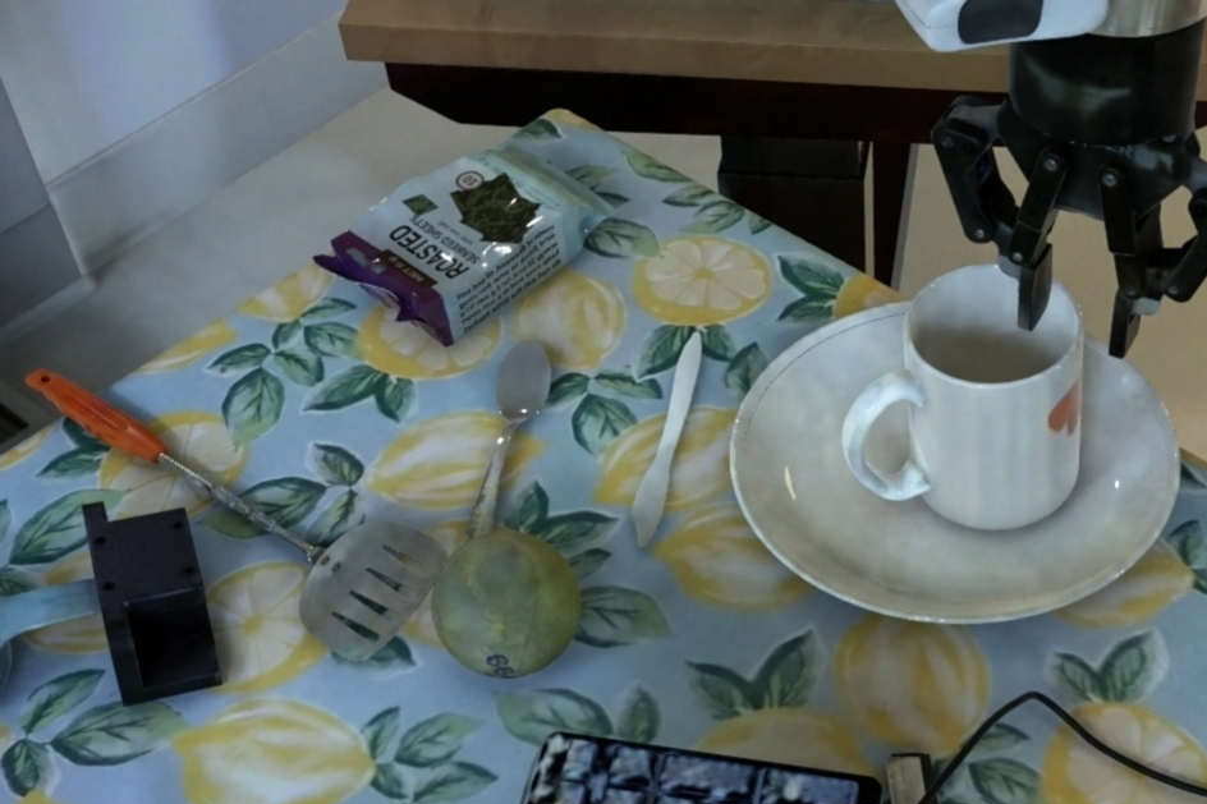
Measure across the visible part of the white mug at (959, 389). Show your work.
Actual span ≈ 9.3 cm
Endpoints: (891, 372), (1080, 419)
Span in pixels = √((1080 - 891)² + (419 - 372)²) = 195 px
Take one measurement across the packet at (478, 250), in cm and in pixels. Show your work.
Actual span ≈ 9.2 cm
Endpoints: (420, 176), (516, 300)
Span in pixels = √((516 - 420)² + (300 - 176)²) = 157 px
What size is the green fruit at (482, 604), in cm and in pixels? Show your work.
Actual span ≈ 6.7 cm
Endpoints: (429, 604), (581, 604)
Span in pixels = 581 - 429 = 152 px
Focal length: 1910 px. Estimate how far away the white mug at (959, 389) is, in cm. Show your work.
Depth = focal length × actual span / span in pixels = 1910 × 9.3 / 195 = 91.1 cm
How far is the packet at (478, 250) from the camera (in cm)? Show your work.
Depth = focal length × actual span / span in pixels = 1910 × 9.2 / 157 = 111.9 cm
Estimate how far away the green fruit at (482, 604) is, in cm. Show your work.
Depth = focal length × actual span / span in pixels = 1910 × 6.7 / 152 = 84.2 cm
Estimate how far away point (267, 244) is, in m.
2.282
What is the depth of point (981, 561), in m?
0.910
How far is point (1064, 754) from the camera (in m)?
0.842
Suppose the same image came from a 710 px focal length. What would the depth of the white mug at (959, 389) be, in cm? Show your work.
Depth = focal length × actual span / span in pixels = 710 × 9.3 / 195 = 33.9 cm
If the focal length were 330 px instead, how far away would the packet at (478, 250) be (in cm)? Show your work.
Depth = focal length × actual span / span in pixels = 330 × 9.2 / 157 = 19.3 cm
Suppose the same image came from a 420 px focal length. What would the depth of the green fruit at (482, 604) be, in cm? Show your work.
Depth = focal length × actual span / span in pixels = 420 × 6.7 / 152 = 18.5 cm
